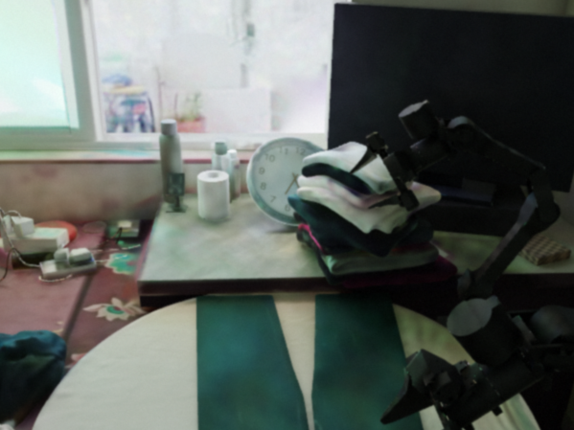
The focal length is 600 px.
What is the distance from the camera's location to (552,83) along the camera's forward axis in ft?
5.475

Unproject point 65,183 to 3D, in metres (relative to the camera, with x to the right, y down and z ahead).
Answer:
(-0.759, -0.108, 2.066)

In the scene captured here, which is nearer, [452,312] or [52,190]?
[452,312]

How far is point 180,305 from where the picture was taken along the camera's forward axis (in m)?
1.547

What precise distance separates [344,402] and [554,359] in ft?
2.006

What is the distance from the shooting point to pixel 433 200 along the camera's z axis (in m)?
1.592

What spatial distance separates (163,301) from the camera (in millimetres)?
1631

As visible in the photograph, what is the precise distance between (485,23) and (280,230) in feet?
2.756

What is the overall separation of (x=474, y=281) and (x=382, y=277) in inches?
9.88

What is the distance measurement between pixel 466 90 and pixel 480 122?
104mm

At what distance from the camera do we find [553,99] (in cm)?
168.3

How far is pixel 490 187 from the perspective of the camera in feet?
6.314

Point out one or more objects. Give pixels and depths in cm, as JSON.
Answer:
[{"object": "dark green trousers", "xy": [266, 396], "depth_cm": 123.5}, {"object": "white paper roll", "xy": [212, 204], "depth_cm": 188.6}, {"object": "folded grey-green cloth", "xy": [358, 259], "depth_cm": 152.6}, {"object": "power strip", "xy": [34, 237], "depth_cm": 180.6}]

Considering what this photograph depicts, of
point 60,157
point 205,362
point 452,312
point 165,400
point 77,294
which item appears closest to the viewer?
point 452,312

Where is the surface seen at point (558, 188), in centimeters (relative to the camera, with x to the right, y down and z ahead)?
(80.1, -7.9, 176.9)

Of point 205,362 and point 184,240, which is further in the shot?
point 184,240

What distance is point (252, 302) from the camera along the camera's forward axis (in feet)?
5.103

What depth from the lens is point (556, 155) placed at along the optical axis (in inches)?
68.37
